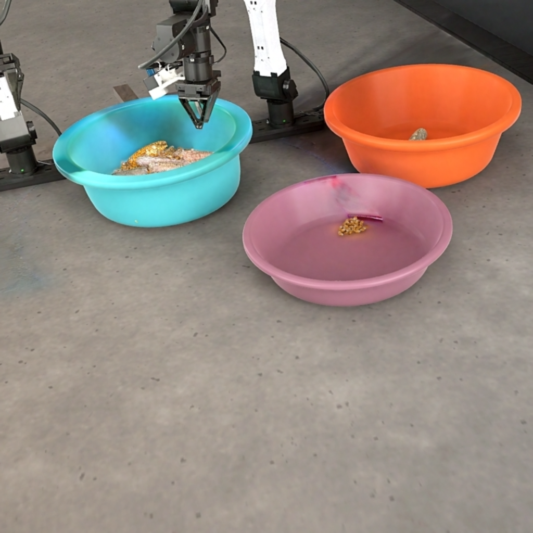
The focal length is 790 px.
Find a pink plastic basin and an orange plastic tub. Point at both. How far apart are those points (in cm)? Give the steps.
Pink plastic basin: at (303, 215), depth ≈ 154.8 cm
Orange plastic tub: at (473, 109), depth ≈ 177.6 cm
Offset across the image ≈ 47.1 cm
Depth offset = 177.6 - 154.8 = 22.8 cm
Straight-line distance = sqrt(offset across the image^2 + depth offset^2) = sqrt(47.1^2 + 22.8^2) = 52.3 cm
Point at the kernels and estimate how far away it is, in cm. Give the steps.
Location: (345, 226)
Opposite edges: (338, 229), (363, 222)
Size in pixels = sqrt((363 - 338)^2 + (229 - 222)^2) = 26 px
Actual size ≈ 5.3 cm
Distance from the camera = focal length * actual size / size in pixels = 790 * 5.3 / 26 = 161.0 cm
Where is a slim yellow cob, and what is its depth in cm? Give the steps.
Location: (132, 164)
Opposite edges: (127, 164), (165, 141)
Size in pixels = sqrt((165 - 127)^2 + (164 - 141)^2) = 44 px
Actual size ≈ 10.5 cm
Distance from the camera = focal length * actual size / size in pixels = 790 * 10.5 / 44 = 188.5 cm
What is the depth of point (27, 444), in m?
1.159
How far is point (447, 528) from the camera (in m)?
0.963
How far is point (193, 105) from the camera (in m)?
1.790
